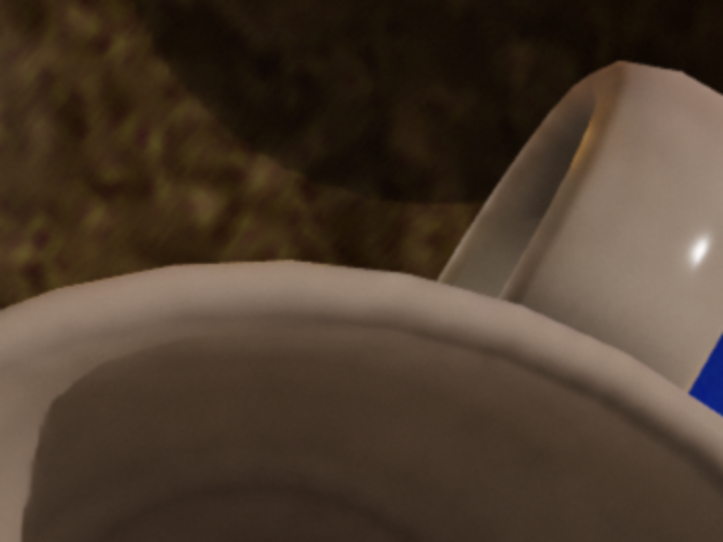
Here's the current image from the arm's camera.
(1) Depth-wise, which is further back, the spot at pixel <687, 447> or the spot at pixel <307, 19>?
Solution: spot at pixel <307, 19>
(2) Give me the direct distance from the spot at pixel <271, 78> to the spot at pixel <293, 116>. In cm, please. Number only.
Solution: 0.6
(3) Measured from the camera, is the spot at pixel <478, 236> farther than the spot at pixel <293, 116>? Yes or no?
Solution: No
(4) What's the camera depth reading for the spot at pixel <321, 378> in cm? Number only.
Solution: 11.3
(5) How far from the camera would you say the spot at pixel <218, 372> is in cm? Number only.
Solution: 11.2
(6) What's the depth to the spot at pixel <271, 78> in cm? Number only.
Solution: 19.4
